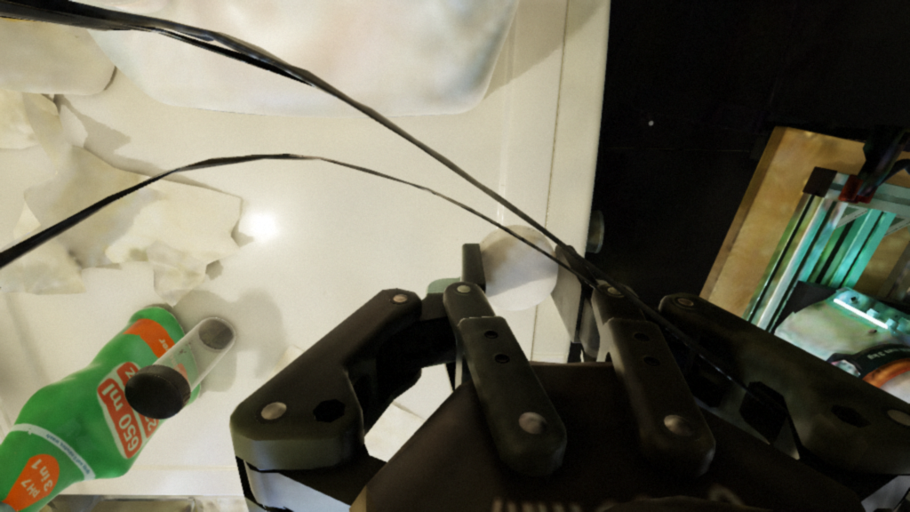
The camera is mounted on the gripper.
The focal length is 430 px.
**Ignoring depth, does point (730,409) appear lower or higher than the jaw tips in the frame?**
lower

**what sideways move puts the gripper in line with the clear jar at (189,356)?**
left by 266 mm

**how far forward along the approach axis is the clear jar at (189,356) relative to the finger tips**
171 mm

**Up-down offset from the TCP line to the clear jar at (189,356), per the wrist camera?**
down by 171 mm

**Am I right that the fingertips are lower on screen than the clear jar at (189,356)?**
no

